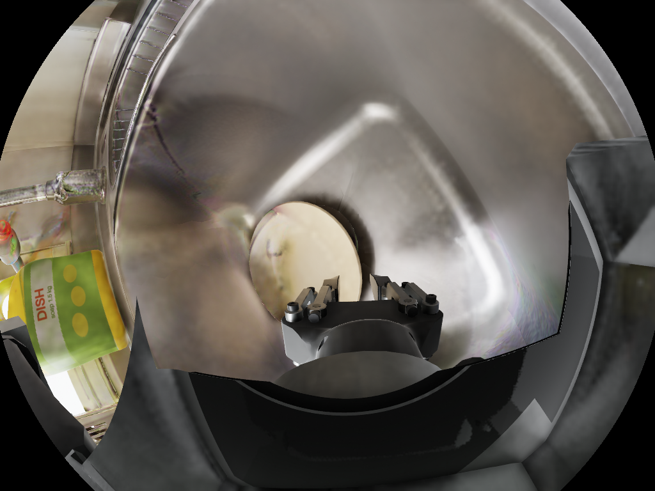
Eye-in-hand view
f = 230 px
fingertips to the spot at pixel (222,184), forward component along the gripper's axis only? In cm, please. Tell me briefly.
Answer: Roughly 3.0 centimeters ahead of the tips.
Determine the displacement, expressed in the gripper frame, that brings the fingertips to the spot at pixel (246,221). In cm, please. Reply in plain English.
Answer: To get to the spot at pixel (246,221): 16.9 centimeters to the left, 5.2 centimeters up and 12.4 centimeters forward.
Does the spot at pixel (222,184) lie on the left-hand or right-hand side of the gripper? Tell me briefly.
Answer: Left for the spot at pixel (222,184).
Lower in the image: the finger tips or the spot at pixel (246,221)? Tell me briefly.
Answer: In the image, the finger tips appear lower than the spot at pixel (246,221).
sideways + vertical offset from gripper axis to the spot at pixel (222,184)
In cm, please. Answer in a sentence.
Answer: The sideways and vertical offset from the gripper's axis to the spot at pixel (222,184) is 16.1 centimeters to the left and 10.4 centimeters up.
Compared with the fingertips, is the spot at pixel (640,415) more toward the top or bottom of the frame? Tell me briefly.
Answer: The spot at pixel (640,415) is closer to the bottom edge than the fingertips.
